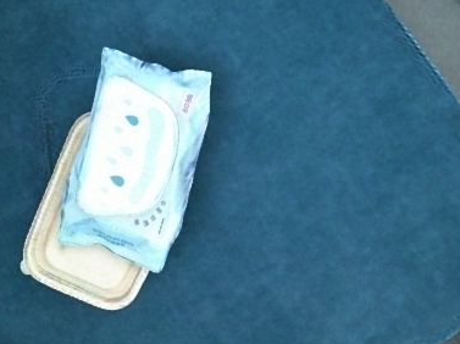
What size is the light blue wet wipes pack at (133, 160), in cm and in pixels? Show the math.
Physical size ~ 18.2 cm
Endpoints: (111, 251), (158, 64)
Apparent size = sqrt((158 - 111)**2 + (251 - 64)**2) = 193 px
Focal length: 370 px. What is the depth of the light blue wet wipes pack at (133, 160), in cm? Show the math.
Distance = focal length * physical size / apparent size = 370 * 18.2 / 193 = 34.9 cm
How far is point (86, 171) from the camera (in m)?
0.341
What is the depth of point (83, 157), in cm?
34.7
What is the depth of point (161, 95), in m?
0.342
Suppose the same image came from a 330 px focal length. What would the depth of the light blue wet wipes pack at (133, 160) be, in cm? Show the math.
Distance = focal length * physical size / apparent size = 330 * 18.2 / 193 = 31.1 cm
